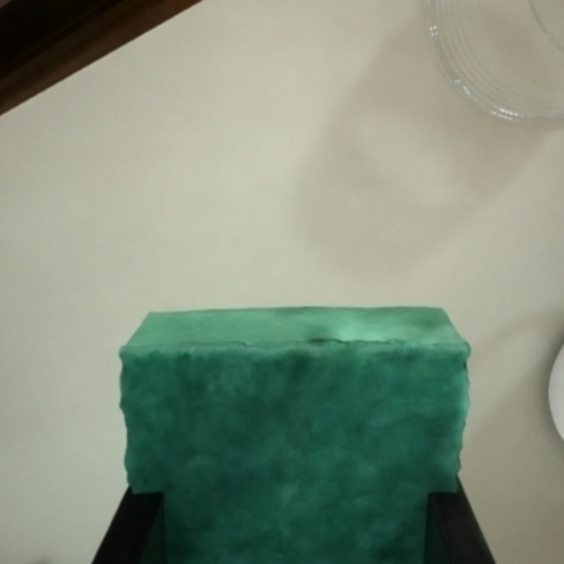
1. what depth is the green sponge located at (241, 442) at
roughly 9.9cm
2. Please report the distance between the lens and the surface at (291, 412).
roughly 9.7cm
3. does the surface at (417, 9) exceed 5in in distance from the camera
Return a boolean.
true
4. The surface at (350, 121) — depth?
roughly 22.6cm
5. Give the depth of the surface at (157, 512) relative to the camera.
roughly 9.6cm
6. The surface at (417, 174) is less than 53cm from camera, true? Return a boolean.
true
